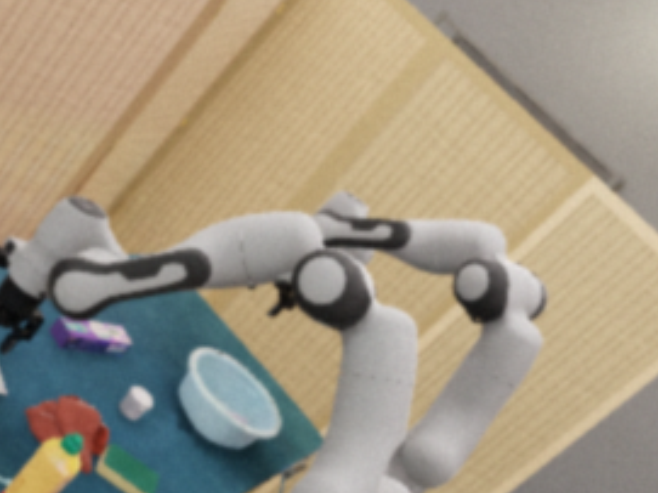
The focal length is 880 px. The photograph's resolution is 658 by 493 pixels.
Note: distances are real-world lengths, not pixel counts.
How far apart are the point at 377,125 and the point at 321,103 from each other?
183 millimetres

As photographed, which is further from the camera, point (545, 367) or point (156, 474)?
point (545, 367)

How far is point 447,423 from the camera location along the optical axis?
1.654 metres

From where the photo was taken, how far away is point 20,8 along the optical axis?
2037mm

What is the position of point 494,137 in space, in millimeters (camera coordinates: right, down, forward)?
(440, -290, 2537)

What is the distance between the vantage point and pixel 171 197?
9.258 feet

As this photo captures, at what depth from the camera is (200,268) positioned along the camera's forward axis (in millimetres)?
1309

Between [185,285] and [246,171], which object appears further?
[246,171]

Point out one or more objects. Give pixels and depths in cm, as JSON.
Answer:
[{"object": "yellow bottle", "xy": [54, 465], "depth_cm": 110.5}, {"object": "light-blue basin", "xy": [205, 404], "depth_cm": 181.6}, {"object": "purple toothpaste box", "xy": [108, 336], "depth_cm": 179.3}, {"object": "sponge", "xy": [122, 465], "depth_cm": 150.2}]

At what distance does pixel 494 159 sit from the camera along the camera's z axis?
8.345ft

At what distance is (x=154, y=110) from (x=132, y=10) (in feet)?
1.104

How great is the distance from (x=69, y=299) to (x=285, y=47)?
1583 mm

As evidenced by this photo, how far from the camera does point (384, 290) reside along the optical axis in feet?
8.701

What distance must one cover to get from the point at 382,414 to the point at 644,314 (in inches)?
57.00

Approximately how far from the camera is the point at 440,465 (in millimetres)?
1614

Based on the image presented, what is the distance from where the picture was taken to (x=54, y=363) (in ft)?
5.399

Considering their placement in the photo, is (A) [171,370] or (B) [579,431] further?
(B) [579,431]

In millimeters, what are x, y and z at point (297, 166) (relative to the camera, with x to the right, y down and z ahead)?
(-98, -236, 2676)
